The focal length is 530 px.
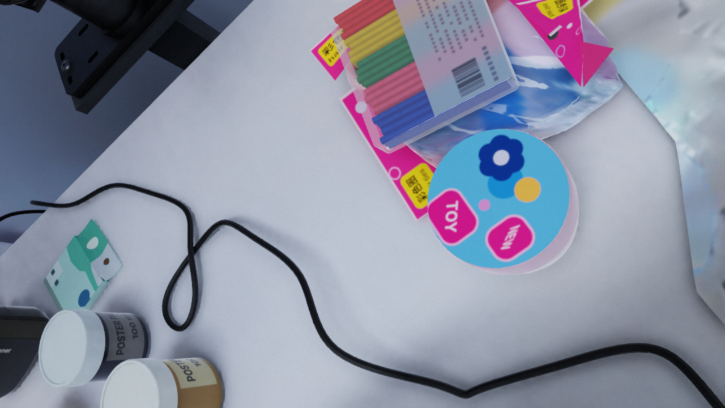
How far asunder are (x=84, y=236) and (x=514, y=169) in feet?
1.305

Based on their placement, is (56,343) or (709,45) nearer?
(709,45)

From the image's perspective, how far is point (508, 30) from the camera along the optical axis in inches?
10.76

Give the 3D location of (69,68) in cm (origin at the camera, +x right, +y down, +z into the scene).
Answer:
(-28.3, -13.0, 51.0)

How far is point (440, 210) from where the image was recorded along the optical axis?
24.9cm

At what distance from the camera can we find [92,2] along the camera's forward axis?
443 mm

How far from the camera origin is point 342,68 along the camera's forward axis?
0.325 meters

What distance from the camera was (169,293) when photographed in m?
0.409

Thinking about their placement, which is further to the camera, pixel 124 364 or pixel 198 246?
pixel 198 246

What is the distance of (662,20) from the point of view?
10.47 inches

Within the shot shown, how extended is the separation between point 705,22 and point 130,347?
0.415m

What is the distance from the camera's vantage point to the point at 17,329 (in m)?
0.443

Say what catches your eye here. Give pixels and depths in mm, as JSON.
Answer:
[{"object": "green card package", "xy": [92, 267], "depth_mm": 452}, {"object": "rainbow striped packet", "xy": [399, 98], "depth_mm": 271}, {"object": "black cable", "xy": [500, 382], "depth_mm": 277}]

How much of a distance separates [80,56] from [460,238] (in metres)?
0.440

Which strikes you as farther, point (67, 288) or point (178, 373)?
point (67, 288)

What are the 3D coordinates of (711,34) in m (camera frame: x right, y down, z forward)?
(0.164, -0.079, 0.248)

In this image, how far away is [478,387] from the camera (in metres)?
0.281

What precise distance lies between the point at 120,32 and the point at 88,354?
28.2 centimetres
